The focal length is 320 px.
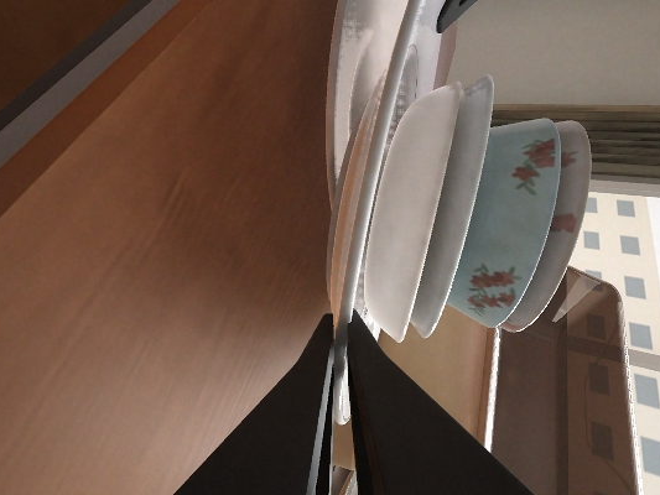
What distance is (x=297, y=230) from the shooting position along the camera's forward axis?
0.209 meters

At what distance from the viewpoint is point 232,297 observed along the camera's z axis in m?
0.156

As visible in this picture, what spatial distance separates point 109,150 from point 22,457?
86 mm

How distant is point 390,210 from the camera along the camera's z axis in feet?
0.439

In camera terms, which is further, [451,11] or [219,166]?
[451,11]

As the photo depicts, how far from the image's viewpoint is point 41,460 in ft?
0.291

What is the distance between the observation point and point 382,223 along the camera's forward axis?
138 millimetres

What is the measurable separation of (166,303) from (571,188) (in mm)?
165

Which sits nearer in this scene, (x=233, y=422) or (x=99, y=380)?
(x=99, y=380)

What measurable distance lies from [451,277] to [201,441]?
140 millimetres

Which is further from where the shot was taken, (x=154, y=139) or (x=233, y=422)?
(x=233, y=422)

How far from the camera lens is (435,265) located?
0.132 m

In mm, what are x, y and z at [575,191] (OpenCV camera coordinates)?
(98, -22, 125)

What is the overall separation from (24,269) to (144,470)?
3.68 inches

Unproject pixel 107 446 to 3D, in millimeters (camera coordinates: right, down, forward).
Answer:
(-75, 67, 107)

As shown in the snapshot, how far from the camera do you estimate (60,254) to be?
0.084 m

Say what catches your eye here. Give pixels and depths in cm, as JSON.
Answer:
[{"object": "white dish", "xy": [401, 250], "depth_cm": 13.1}, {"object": "light blue bowl", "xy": [519, 319], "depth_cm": 15.1}]

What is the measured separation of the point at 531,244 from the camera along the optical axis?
12.8cm
